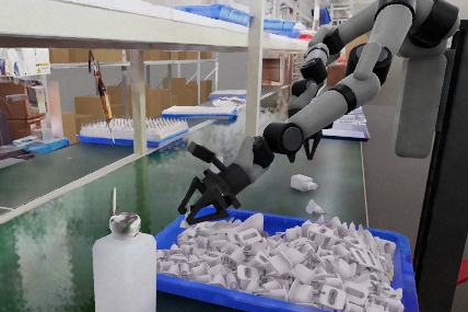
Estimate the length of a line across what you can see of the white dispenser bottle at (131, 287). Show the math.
Actual size ~ 8.3 cm
Opposite edges: (94, 289), (156, 286)
Apparent size = sqrt((156 - 94)**2 + (289 - 286)**2) = 62 px
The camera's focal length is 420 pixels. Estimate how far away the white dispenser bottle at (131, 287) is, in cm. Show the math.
Distance = focal length * actual size / apparent size = 420 * 8.3 / 62 = 56.2 cm
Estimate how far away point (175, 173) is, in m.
1.39
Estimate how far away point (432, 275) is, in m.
1.32
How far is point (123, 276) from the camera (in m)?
0.52
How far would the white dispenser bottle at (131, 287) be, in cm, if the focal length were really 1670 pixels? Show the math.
Distance = focal length * actual size / apparent size = 1670 * 8.3 / 62 = 223.6 cm
